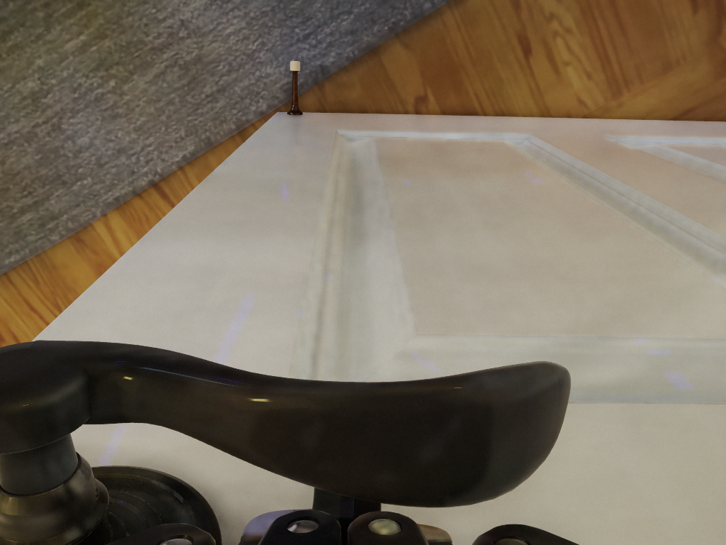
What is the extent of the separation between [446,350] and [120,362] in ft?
0.487

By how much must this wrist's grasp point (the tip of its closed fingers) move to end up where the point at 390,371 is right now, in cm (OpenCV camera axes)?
(1.3, -1.4, 8.9)

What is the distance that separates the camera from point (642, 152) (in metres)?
0.668

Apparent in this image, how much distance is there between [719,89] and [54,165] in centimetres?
110.2

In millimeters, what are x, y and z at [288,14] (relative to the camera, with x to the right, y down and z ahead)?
(-115, -396, 917)

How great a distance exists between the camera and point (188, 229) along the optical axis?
0.363 metres

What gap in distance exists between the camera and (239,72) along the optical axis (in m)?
0.947

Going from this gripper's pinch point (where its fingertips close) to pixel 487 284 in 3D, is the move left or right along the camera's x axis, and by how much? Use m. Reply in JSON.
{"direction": "right", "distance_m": 0.064}

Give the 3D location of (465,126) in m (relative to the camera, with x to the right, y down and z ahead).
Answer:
(0.144, -0.205, 0.840)

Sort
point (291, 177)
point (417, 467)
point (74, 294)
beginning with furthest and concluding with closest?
point (74, 294), point (291, 177), point (417, 467)

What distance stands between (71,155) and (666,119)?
3.242 ft

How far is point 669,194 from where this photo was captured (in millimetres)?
478

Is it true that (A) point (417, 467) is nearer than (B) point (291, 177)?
Yes

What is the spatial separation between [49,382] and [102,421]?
0.044 ft

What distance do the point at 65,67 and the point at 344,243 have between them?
0.787 metres

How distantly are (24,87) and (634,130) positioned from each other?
3.065ft

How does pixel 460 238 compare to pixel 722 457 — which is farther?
pixel 460 238

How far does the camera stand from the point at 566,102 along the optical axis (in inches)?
38.52

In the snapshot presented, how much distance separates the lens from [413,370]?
0.227 meters

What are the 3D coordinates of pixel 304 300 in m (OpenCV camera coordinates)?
(-0.026, 0.013, 0.269)

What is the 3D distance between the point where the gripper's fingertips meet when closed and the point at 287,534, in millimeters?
50

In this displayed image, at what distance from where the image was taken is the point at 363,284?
12.13 inches

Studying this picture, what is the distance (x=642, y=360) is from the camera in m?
0.234

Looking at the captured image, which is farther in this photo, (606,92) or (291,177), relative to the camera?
(606,92)

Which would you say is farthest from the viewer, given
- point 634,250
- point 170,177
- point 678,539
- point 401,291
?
point 170,177

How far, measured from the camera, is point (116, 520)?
0.431 feet

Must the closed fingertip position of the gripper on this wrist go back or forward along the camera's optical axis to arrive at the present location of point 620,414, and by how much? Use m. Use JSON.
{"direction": "forward", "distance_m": 0.053}
